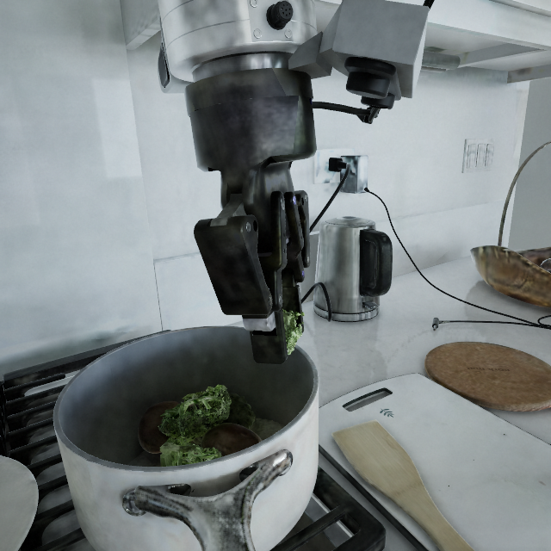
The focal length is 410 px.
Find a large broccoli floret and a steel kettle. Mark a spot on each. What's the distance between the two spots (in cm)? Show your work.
Large broccoli floret: at (195, 425), depth: about 35.0 cm
Steel kettle: at (355, 276), depth: about 78.8 cm
Difference in the image plane: about 25.5 cm
Depth difference = 78.8 - 35.0 = 43.8 cm
Total distance = sqrt(difference in the image plane^2 + depth difference^2) = sqrt(25.5^2 + 43.8^2) = 50.7 cm
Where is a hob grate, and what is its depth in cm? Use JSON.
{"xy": [18, 451], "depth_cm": 42.0}
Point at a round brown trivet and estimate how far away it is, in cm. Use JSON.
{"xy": [443, 364], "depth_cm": 62.5}
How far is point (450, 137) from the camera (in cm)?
111.1
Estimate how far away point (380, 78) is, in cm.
18.8
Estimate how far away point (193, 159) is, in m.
0.729
